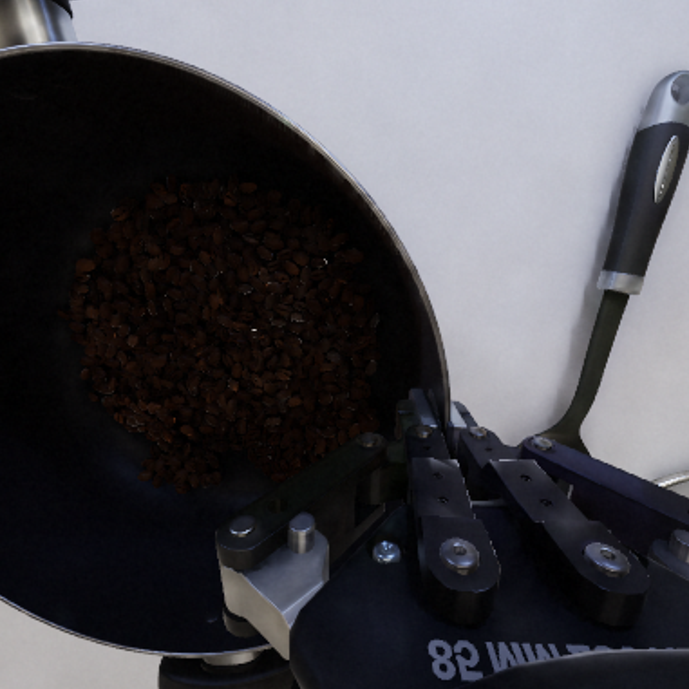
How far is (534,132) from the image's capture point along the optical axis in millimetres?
242

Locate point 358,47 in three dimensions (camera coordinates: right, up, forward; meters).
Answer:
(0.009, 0.180, 0.235)

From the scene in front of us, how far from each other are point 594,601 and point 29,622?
0.485 m

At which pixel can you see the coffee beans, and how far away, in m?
(183, 472), 0.258 m

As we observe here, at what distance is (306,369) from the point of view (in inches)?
9.42

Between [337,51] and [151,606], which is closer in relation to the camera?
[151,606]

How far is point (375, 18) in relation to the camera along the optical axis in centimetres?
23.1

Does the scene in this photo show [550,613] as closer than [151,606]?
Yes

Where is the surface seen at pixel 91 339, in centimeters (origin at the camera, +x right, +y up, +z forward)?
(-16.1, 0.3, 24.3)

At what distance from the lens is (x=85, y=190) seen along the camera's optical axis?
0.688ft

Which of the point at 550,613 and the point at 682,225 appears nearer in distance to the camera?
the point at 550,613

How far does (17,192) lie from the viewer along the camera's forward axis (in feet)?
0.608

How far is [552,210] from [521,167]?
3.5cm

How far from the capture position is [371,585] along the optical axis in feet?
0.232

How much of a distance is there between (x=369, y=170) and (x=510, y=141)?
9.1 cm

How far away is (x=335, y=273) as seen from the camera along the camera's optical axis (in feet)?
0.720

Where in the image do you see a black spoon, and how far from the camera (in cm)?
(660, 172), 22.1 cm

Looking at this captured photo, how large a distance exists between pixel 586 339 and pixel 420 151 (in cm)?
17.5

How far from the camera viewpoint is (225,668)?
0.604 feet
